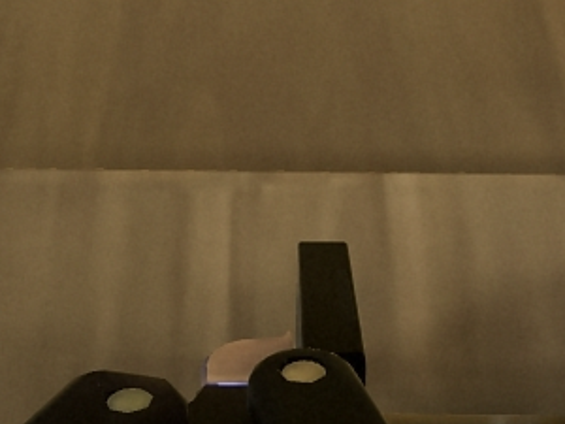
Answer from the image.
how far away is the surface at x=477, y=270 from the camera in this shot
A) 6.3 cm
B) 9.6 cm
C) 21.9 cm
D) 14.5 cm
C)

is the surface at x=462, y=44 further away than 59 cm from cam
A) No
B) Yes
A)

Distance from the surface at x=221, y=168 to the surface at x=462, y=44?
A) 5.5 cm
B) 9.8 cm
B)

Is the surface at x=170, y=80 less than 70 cm away from where the picture was taken?
A) No
B) Yes
B)

